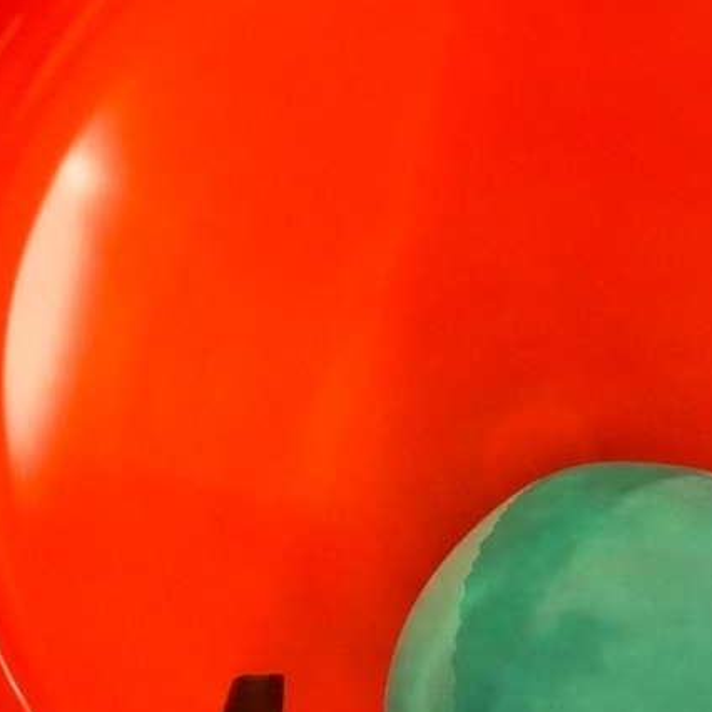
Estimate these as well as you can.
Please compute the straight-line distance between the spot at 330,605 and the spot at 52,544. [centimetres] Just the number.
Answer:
4.0
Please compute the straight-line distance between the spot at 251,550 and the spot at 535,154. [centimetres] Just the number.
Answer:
6.5
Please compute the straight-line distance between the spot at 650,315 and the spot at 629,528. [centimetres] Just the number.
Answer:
4.2
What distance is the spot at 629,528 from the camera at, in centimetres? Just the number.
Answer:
13.5
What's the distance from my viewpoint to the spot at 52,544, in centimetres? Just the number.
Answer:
18.0
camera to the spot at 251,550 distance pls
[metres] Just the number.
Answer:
0.178
